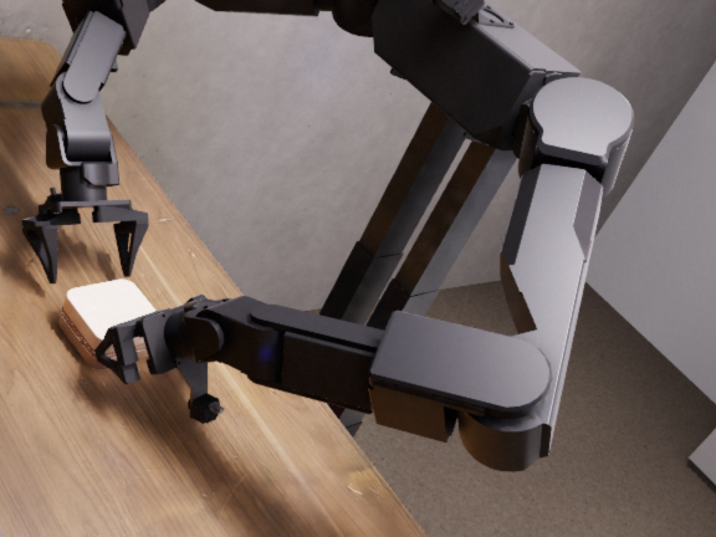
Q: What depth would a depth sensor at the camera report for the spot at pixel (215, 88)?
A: 1.96 m
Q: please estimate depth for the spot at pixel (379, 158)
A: 2.49 m
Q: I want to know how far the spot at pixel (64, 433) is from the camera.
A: 0.96 m
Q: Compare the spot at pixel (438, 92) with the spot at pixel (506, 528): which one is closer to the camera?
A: The spot at pixel (438, 92)
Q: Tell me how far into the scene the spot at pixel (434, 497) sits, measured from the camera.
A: 2.39 m
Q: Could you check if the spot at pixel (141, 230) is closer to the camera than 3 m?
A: Yep
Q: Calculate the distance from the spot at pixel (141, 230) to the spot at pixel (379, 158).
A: 1.41 m
